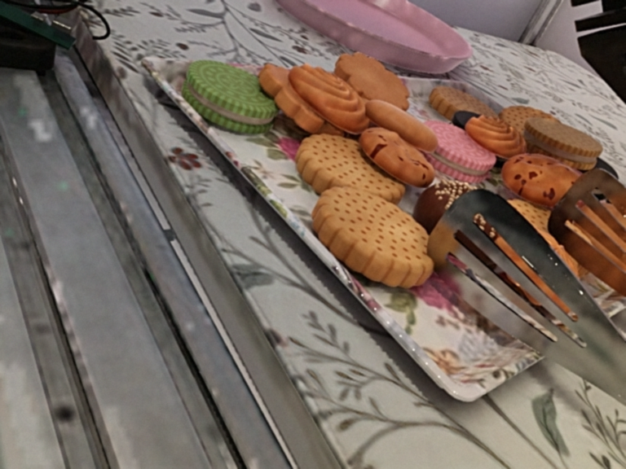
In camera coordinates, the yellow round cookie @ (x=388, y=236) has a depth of 22 centimetres.
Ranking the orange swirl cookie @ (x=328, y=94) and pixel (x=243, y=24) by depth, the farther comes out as pixel (x=243, y=24).
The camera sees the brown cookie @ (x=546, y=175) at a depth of 30 centimetres.
